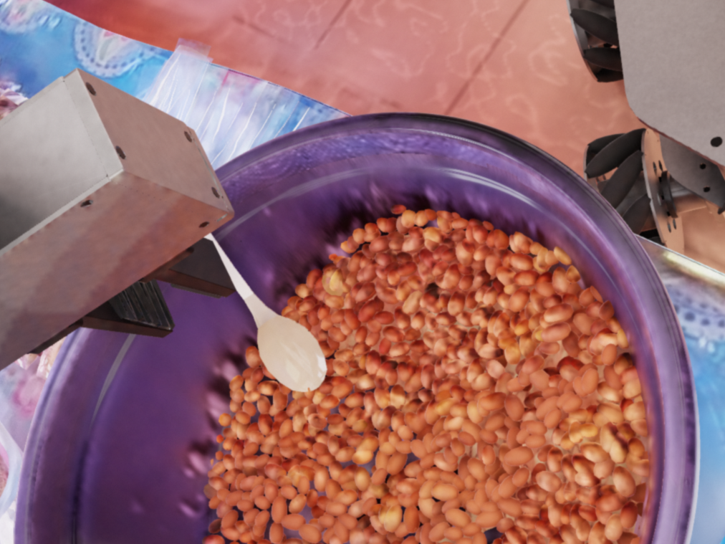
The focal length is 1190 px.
The estimated depth of the white plastic spoon located at x=282, y=336 from the camera is 25.8 inches.
The Euclidean distance from the peanut located at x=543, y=477 to the point at x=501, y=401 measures 1.7 inches.
Straight-line distance, the point at x=265, y=396 to the peanuts located at x=497, y=311: 6.2 inches.
Along the camera's viewing axis, the peanut located at x=543, y=477 is 21.5 inches out.
Seen from the camera, of the point at x=177, y=428 and the point at x=698, y=22 the further one is the point at x=698, y=22.
Of the point at x=210, y=255 and the point at x=265, y=396, the one sitting further away is the point at x=265, y=396.
